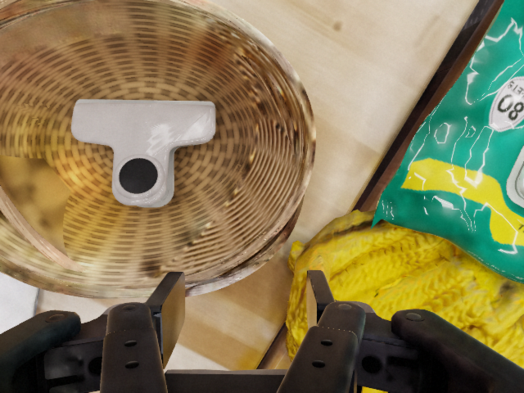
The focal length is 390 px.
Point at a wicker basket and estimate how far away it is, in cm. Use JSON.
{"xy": [34, 182], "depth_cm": 25.8}
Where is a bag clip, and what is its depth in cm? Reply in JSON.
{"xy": [151, 169], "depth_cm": 23.4}
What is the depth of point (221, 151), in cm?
27.4
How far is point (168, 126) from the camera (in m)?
0.244
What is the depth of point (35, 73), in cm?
23.3
